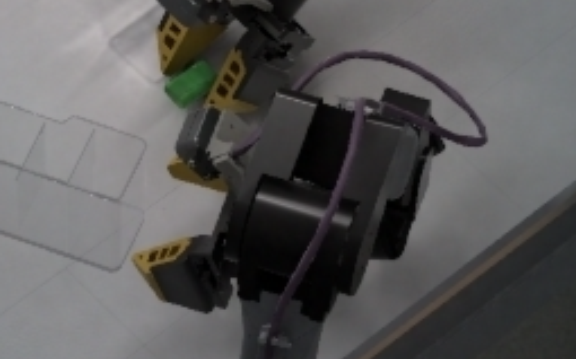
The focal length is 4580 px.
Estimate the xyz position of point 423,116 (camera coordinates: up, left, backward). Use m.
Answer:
(0.047, -0.101, -3.396)

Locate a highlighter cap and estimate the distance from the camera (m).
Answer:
[202, 80], 3.581 m

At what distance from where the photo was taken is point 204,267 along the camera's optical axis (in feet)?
11.122

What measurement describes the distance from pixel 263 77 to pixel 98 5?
16.9 centimetres

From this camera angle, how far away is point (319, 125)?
10.226 feet

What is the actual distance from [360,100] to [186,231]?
45.7 cm

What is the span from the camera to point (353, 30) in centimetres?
363.2

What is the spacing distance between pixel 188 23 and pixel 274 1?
0.275 feet

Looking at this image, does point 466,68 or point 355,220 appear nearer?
point 355,220

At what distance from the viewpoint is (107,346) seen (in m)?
3.459

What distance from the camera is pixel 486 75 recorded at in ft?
11.852

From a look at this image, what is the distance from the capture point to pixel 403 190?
129.11 inches

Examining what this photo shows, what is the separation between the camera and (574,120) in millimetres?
3591

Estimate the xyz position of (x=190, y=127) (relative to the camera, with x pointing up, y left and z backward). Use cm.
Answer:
(3.8, 7.2, -336.9)

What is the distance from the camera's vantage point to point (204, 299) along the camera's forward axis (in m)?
3.402

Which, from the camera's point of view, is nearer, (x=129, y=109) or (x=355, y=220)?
(x=355, y=220)

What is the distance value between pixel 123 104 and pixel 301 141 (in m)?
0.523

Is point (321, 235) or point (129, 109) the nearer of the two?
point (321, 235)
